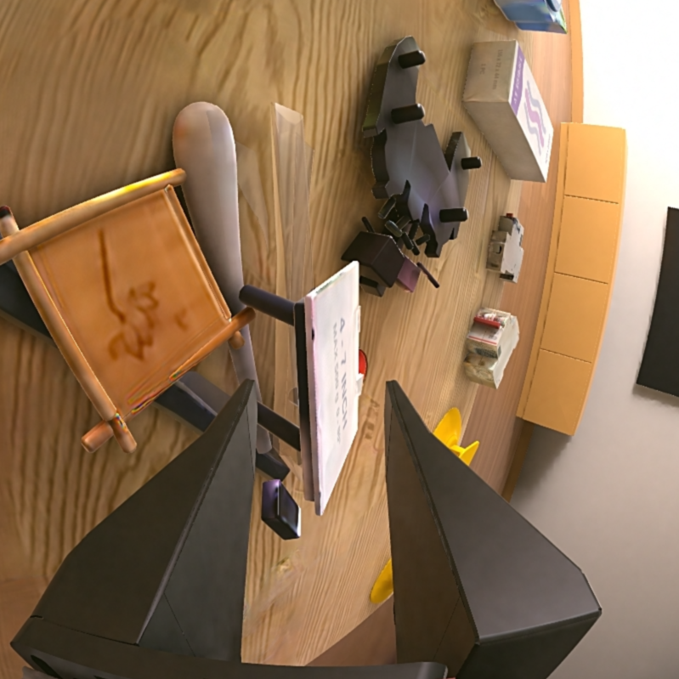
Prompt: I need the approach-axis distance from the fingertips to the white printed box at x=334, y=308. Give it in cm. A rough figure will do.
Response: approx. 6 cm

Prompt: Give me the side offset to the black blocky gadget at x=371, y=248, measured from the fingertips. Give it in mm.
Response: 26 mm right

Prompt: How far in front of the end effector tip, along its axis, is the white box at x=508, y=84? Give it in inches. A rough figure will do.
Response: approx. 9 in

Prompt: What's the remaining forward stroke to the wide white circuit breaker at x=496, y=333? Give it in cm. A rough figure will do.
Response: approx. 27 cm

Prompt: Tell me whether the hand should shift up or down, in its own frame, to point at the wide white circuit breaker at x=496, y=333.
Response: down

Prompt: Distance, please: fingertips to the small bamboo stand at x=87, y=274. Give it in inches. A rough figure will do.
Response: approx. 3 in

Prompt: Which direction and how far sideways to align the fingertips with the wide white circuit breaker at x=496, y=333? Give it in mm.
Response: 174 mm right

